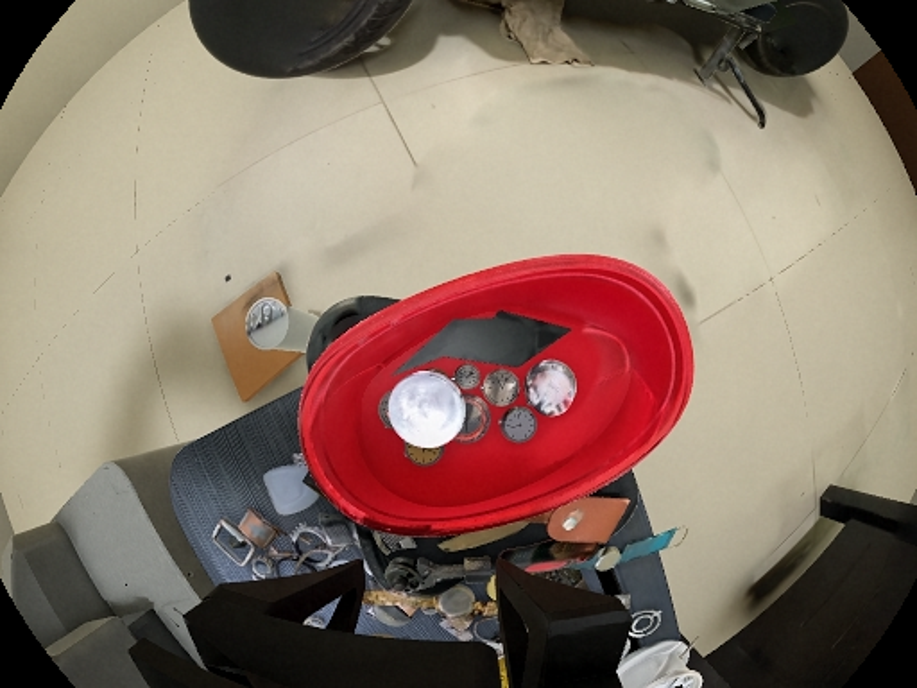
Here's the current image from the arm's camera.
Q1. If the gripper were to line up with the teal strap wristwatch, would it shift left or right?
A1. Right

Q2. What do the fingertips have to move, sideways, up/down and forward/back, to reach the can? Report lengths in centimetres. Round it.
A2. 21 centimeters left, 13 centimeters up and 25 centimeters forward

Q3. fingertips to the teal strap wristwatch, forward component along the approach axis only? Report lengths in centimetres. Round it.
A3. Approximately 11 centimeters

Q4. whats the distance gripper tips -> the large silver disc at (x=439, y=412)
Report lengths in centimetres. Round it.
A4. Approximately 9 centimeters

